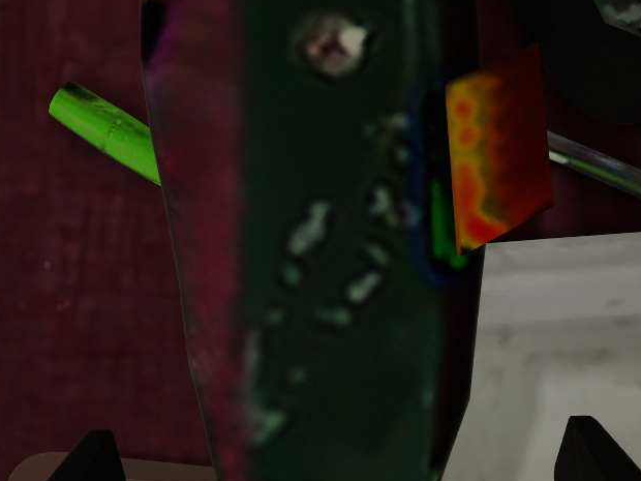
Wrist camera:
### From where this photo was taken, how far away is the green pen @ (102, 127)?
A. 50.0 cm B. 24.3 cm
B. 24.3 cm

### Between the green utility cutter @ (312, 182) and the grey-green pen @ (592, 168), what's the distance?
A. 8.0 cm B. 15.6 cm
B. 15.6 cm

### Give me the range from the camera to the grey-green pen @ (592, 168).
A. 7.3 cm B. 16.5 cm C. 24.7 cm D. 11.0 cm
C. 24.7 cm

### Say the depth of the green utility cutter @ (312, 182).
A. 11.5 cm B. 5.4 cm
A. 11.5 cm

### Need depth of pixel (344, 39) from the camera.
A. 6.3 cm B. 3.4 cm C. 11.8 cm D. 1.8 cm
C. 11.8 cm

